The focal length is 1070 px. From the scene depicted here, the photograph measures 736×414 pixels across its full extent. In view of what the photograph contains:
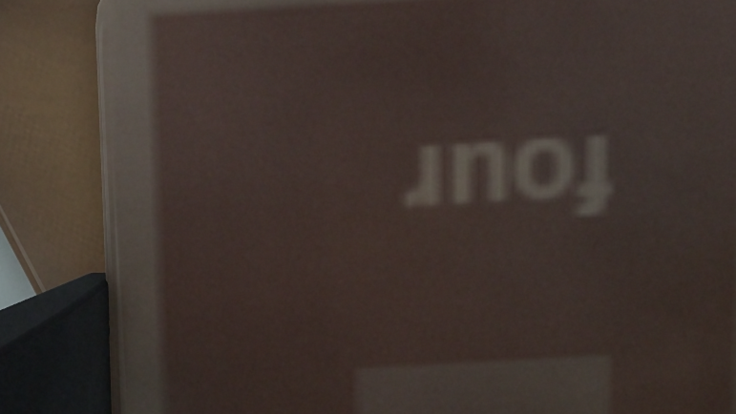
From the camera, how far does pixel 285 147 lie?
0.288 ft

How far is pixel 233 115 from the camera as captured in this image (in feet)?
0.287

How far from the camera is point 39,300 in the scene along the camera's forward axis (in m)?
0.081

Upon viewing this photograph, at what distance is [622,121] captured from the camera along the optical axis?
8.7 cm

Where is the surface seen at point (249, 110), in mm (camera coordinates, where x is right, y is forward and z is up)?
(-10, 88, 8)

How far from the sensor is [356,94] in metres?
0.087

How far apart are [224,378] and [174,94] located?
0.079ft

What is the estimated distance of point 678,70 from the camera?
0.086m

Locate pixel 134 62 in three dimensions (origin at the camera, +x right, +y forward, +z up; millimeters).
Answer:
(-19, 87, 12)

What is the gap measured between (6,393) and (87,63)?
64mm

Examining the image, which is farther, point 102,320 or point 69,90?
point 69,90

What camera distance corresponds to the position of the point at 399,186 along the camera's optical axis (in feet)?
0.288

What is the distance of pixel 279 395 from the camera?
0.295ft

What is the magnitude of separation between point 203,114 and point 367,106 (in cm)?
1.3

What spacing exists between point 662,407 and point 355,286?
0.028 m

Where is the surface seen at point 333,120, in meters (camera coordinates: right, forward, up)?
(-0.003, 0.087, 0.007)

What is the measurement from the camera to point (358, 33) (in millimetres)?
87

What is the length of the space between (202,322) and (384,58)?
0.027 metres

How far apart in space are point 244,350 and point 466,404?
0.063 ft

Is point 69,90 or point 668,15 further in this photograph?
point 69,90

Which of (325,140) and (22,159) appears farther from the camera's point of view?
(22,159)
